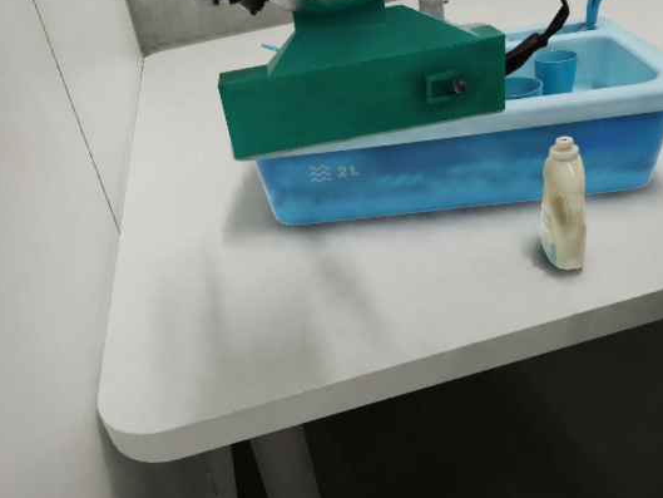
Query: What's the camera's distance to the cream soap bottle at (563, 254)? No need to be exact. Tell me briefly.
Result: 45 cm from the camera.
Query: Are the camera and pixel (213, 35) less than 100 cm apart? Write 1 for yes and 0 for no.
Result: 0
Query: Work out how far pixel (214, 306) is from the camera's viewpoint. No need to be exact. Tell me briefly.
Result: Estimated at 49 cm.
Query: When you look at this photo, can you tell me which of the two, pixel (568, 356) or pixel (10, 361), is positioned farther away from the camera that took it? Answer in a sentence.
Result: Pixel (568, 356) is the more distant one.
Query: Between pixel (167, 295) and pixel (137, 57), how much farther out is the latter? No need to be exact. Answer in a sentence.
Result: Pixel (137, 57) is farther by 75 cm.
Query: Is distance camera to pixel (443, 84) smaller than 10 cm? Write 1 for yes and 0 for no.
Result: 0
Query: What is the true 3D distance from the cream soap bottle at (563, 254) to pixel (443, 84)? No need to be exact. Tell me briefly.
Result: ~22 cm
